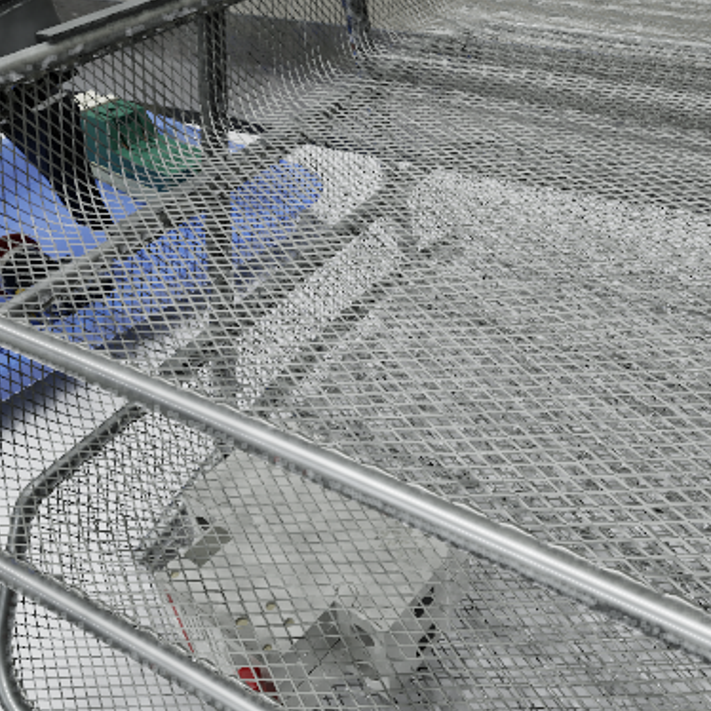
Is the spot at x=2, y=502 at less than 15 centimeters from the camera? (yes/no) No.
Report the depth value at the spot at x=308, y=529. Around 20.2 centimeters.
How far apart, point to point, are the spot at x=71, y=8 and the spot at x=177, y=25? Around 47.7 centimeters.
